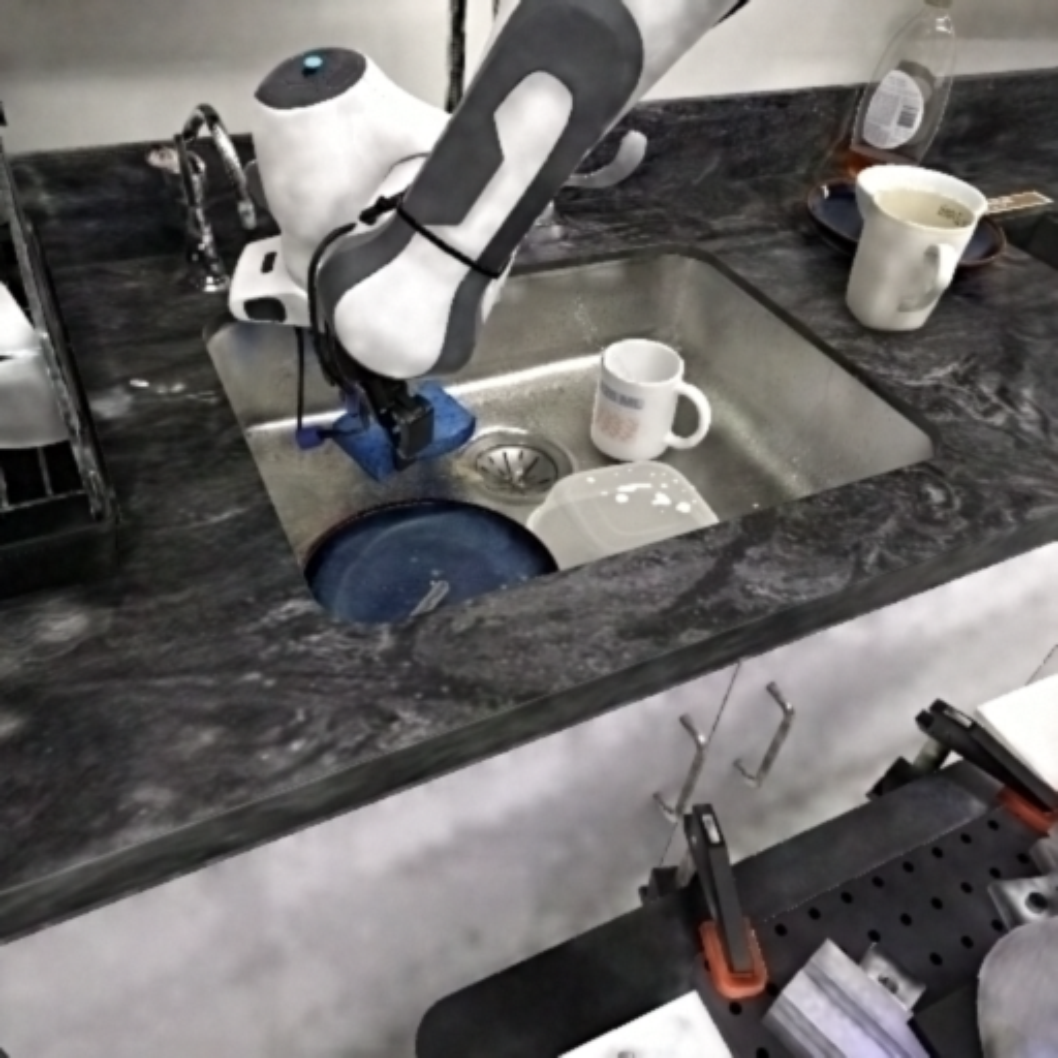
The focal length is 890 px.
Out of the clear soap bottle seen at (889, 108) and the white mug seen at (654, 393), which is closer in?
Answer: That's the white mug.
camera to the mug seen at (908, 288) distance pls
Give it in centimetres.
Answer: I'd say 81 centimetres.
How long is the sink drain strainer, as best you can tell? Give it in centimetres.
Answer: About 10 centimetres.
